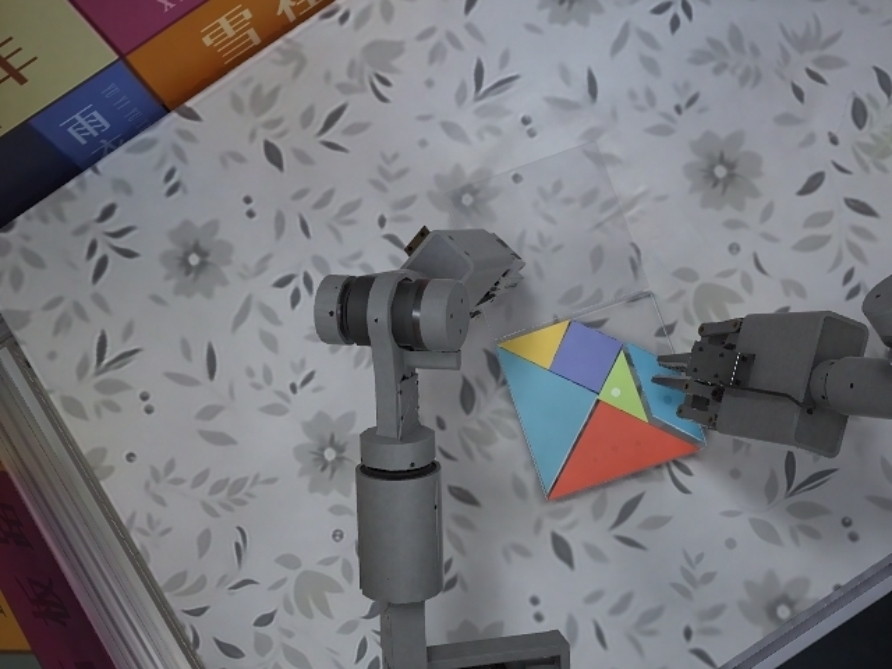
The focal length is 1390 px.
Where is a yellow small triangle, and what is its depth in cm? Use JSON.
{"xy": [534, 347], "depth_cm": 120.8}
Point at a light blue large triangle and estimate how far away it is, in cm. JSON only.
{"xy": [549, 404], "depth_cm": 119.5}
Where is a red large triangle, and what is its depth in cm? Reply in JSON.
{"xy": [613, 438], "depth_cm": 118.2}
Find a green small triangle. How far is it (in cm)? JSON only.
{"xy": [619, 393], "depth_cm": 118.9}
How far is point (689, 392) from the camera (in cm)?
108.9
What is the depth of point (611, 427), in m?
1.184
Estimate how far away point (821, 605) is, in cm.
115.7
